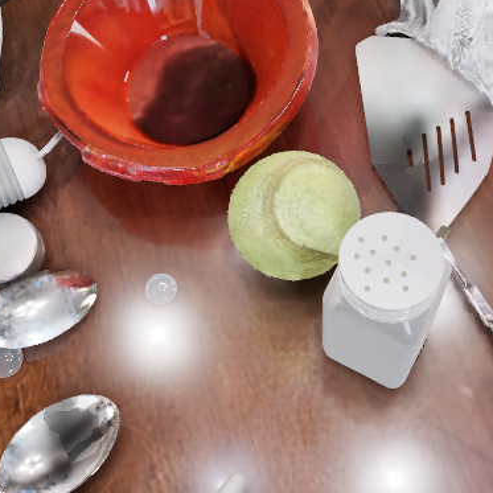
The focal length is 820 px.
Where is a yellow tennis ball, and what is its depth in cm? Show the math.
Position in the image: (288, 205)
Opposite edges: (262, 271), (320, 156)
Size in the image = sqrt((320 - 262)**2 + (271 - 156)**2) = 129 px
Actual size ~ 6.2 cm
Depth = focal length * actual size / size in the image = 820 * 6.2 / 129 = 39.4 cm
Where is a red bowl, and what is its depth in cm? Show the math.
Position in the image: (217, 82)
Opposite edges: (39, 74), (314, 74)
Size in the image = 314 - 39 = 275 px
Actual size ~ 14.6 cm
Depth = focal length * actual size / size in the image = 820 * 14.6 / 275 = 43.5 cm
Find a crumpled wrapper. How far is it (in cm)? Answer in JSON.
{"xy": [487, 41], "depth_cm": 44.2}
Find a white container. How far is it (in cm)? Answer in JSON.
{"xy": [389, 336], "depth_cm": 32.4}
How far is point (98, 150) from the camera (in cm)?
41.4
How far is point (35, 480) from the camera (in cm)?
39.2
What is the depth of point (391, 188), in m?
0.439
